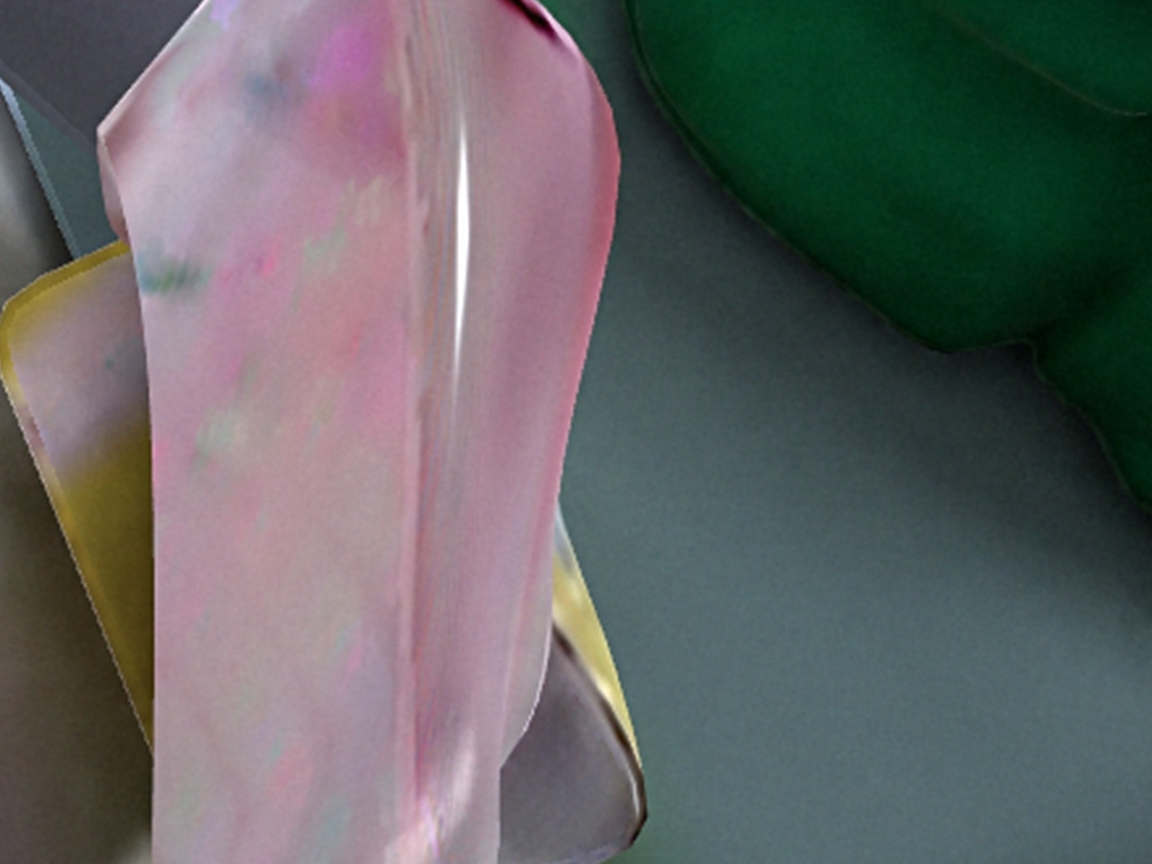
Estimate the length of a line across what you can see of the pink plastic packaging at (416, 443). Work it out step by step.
Physical size ≈ 3.3 cm
Edge pixels: (152, 462), (567, 433)
Apparent size = sqrt((567 - 152)^2 + (462 - 433)^2) = 416 px
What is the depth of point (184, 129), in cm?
10.7
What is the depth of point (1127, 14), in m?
0.197
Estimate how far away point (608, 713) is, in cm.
15.2
